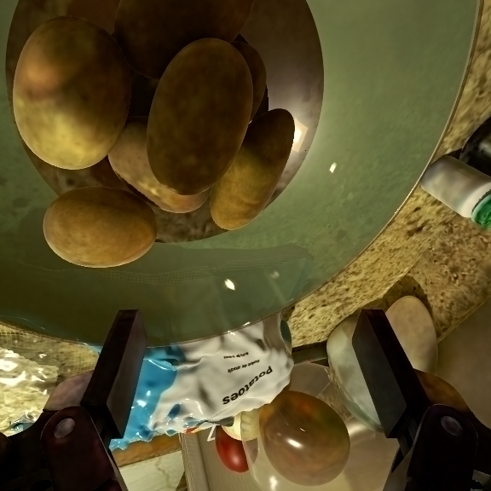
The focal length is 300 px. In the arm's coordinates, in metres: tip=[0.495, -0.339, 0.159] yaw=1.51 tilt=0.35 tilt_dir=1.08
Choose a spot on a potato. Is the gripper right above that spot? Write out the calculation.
Potato: at (81, 215)
Spot straight below the gripper: (194, 181)
Offset right in the picture ≈ -0.070 m
Offset up in the picture ≈ 0.007 m (measured in the arm's xy plane; from this camera angle, the point appears below the landing spot)
Picture right, in the arm's axes = (cos(yaw), sin(yaw)) = (cos(1.51), sin(1.51)) = (0.061, 0.998)
Picture up, in the arm's axes = (-sin(yaw), cos(yaw)) = (-0.998, 0.061)
Move = offset right · picture right + offset up · picture up = -0.070 · (0.061, 0.998) + 0.007 · (-0.998, 0.061) = (-0.011, -0.069) m
Target = tip + move = (0.495, -0.339) + (-0.011, -0.069) = (0.484, -0.408) m
Distance to move = √((-0.011)² + (-0.069)²) = 0.070 m
Lined up (within 0.02 m)? 0.070 ≥ 0.02, so no
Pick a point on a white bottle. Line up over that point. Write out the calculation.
White bottle: at (443, 174)
Spot straight below the gripper: (194, 181)
Offset right in the picture ≈ 0.285 m
Offset up in the picture ≈ -0.063 m (measured in the arm's xy plane; from this camera angle, the point appears above the landing spot)
Picture right, in the arm's axes = (cos(yaw), sin(yaw)) = (cos(1.51), sin(1.51)) = (0.061, 0.998)
Picture up, in the arm's axes = (-sin(yaw), cos(yaw)) = (-0.998, 0.061)
Move = offset right · picture right + offset up · picture up = 0.285 · (0.061, 0.998) + (-0.063) · (-0.998, 0.061) = (0.080, 0.281) m
Target = tip + move = (0.495, -0.339) + (0.080, 0.281) = (0.575, -0.058) m
Distance to move = √(0.080² + 0.281²) = 0.292 m
Lined up before moving (within 0.02 m)? 0.292 ≥ 0.02, so no
